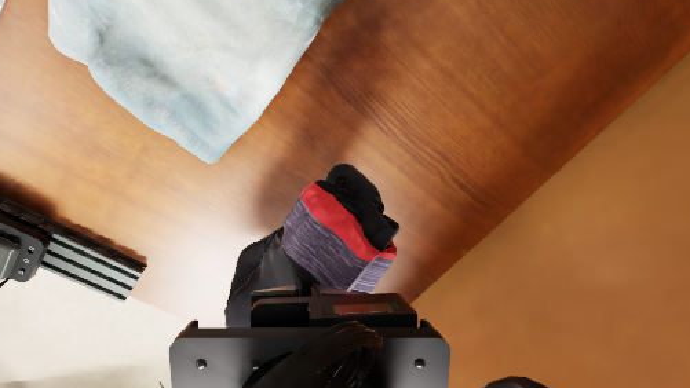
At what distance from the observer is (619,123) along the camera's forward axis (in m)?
0.39

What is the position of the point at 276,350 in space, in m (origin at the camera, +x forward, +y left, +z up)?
(0.098, 0.026, -0.056)

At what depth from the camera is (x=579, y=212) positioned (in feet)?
1.18

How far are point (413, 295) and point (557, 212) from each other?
0.21 meters

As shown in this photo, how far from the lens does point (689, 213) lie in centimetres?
29.1

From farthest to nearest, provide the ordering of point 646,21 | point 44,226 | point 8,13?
1. point 646,21
2. point 44,226
3. point 8,13

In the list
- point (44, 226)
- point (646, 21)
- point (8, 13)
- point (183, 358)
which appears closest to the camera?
point (183, 358)

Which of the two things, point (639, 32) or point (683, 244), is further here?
point (639, 32)

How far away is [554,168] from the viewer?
16.17 inches

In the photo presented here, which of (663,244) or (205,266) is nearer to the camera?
(663,244)

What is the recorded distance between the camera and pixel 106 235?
324 mm

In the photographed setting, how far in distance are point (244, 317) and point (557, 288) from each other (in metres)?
0.32

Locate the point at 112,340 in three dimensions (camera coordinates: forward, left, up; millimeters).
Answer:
(1226, 1154, -722)

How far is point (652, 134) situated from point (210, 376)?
1.544ft

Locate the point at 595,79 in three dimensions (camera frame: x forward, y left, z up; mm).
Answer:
(375, -276, 129)

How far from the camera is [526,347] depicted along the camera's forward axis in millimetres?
311

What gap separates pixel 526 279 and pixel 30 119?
1.879 feet

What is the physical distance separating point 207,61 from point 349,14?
14.7 cm

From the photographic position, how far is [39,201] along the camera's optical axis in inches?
11.53

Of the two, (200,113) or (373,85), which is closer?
(200,113)

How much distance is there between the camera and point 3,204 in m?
0.28

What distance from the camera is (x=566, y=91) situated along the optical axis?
14.70 inches

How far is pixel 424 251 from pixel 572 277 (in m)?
0.15
